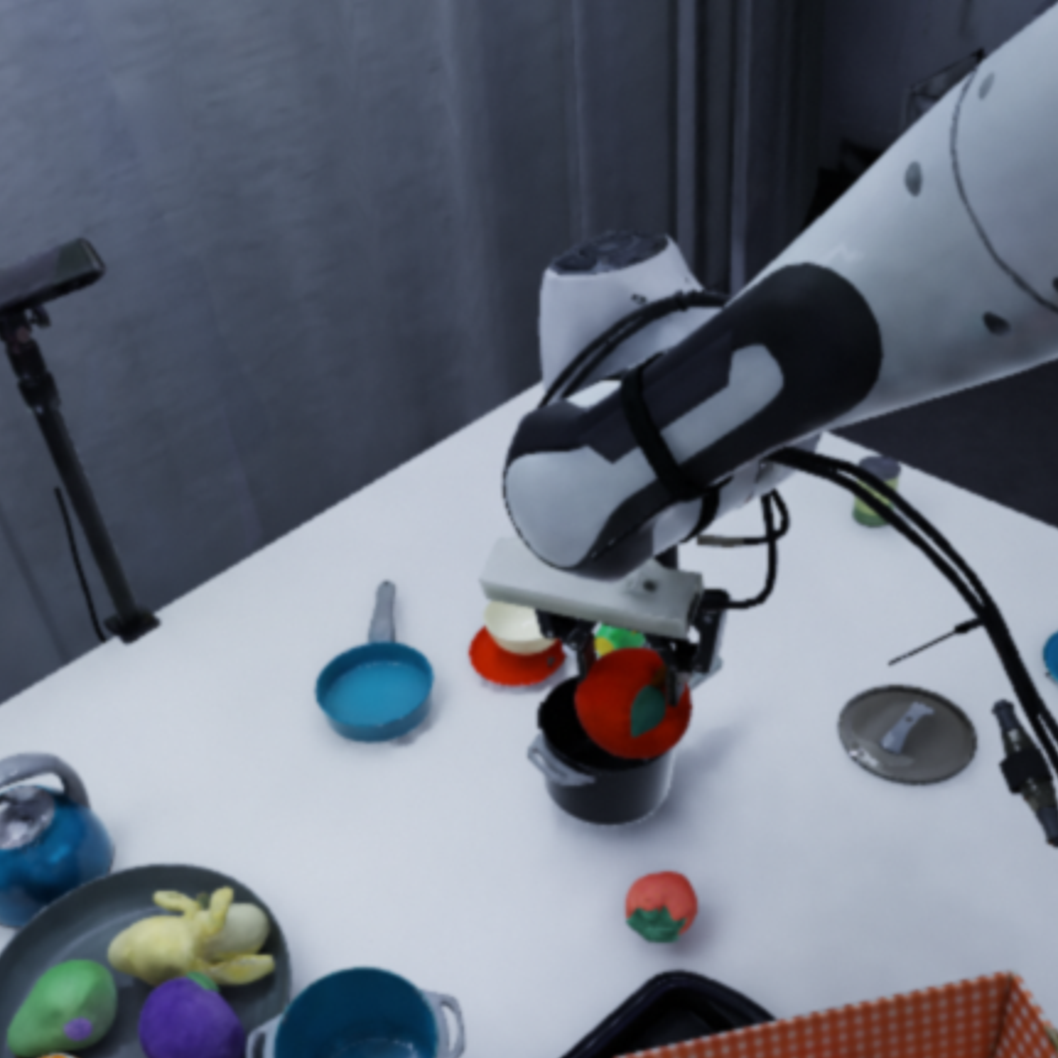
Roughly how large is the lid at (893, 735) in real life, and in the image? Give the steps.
Actual size ≈ 11.2 cm
Edges: (839, 735), (976, 735)
Apparent size = 976 − 839 = 137 px
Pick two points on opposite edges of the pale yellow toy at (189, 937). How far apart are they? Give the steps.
Actual size ≈ 11.6 cm
Edges: (115, 939), (267, 935)
Apparent size = √((267 − 115)² + (939 − 935)²) = 152 px
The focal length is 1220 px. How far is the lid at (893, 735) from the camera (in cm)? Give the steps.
Depth = focal length × actual size ÷ apparent size = 1220 × 11.2 ÷ 137 = 99.7 cm
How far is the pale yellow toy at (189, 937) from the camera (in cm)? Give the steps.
Depth = focal length × actual size ÷ apparent size = 1220 × 11.6 ÷ 152 = 93.1 cm
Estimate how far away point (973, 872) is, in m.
0.951
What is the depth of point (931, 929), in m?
0.919
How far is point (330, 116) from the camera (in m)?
1.852
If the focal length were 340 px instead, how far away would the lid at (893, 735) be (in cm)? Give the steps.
Depth = focal length × actual size ÷ apparent size = 340 × 11.2 ÷ 137 = 27.8 cm
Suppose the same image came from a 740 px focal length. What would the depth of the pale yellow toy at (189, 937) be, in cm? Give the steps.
Depth = focal length × actual size ÷ apparent size = 740 × 11.6 ÷ 152 = 56.5 cm
